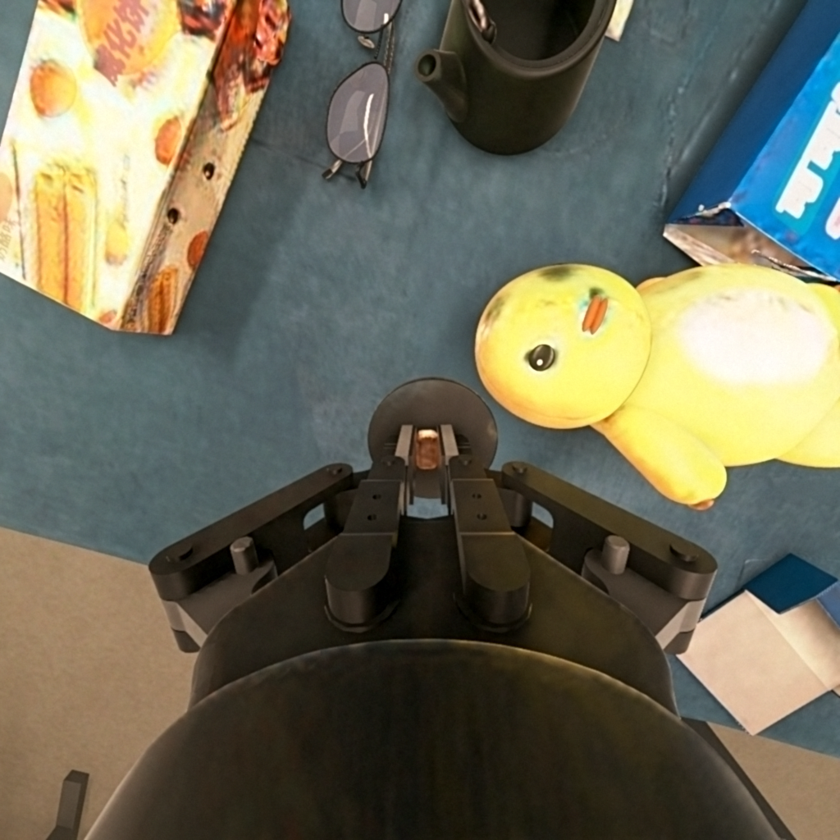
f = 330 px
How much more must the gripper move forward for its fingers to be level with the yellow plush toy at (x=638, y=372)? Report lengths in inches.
approximately 0.9in
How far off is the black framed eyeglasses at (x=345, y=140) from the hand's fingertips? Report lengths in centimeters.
approximately 21.1cm
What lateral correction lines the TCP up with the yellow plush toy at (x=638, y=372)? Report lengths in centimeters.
10.7cm right
